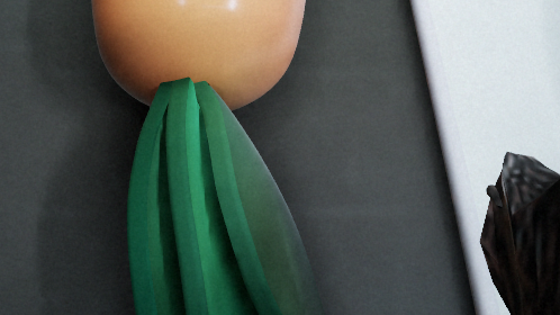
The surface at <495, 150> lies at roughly 0.130 meters from the camera.
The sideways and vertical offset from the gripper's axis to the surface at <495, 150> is 0.055 meters right and 0.022 meters down.
